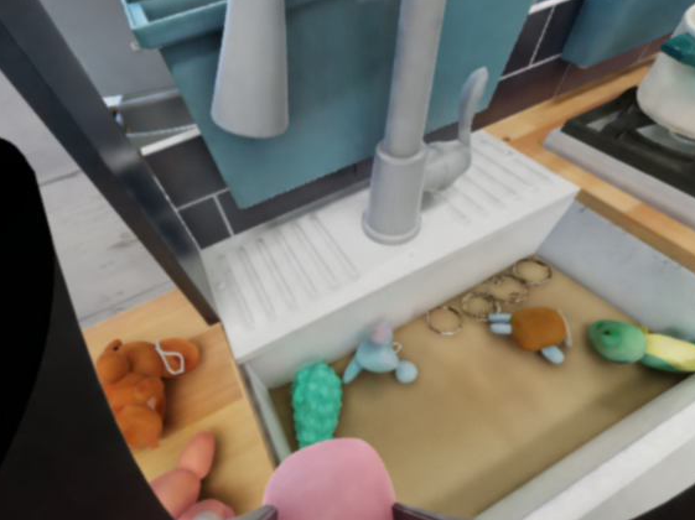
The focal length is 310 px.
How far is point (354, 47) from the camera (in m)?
0.180
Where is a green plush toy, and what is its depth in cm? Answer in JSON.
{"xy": [657, 355], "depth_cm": 24.2}
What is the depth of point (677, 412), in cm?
18.1
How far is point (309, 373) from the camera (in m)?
0.274
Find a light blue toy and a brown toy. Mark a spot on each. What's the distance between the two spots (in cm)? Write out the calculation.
Light blue toy: at (377, 360), depth ≈ 28.1 cm
Brown toy: at (548, 331), depth ≈ 26.7 cm
Gap across the image ≈ 14.6 cm
Depth gap = 28.1 - 26.7 = 1.4 cm
Distance = √(gap across the image² + depth gap²) = √(14.6² + 1.4²) = 14.7 cm
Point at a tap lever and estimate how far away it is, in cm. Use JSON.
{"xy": [467, 107], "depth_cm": 20.8}
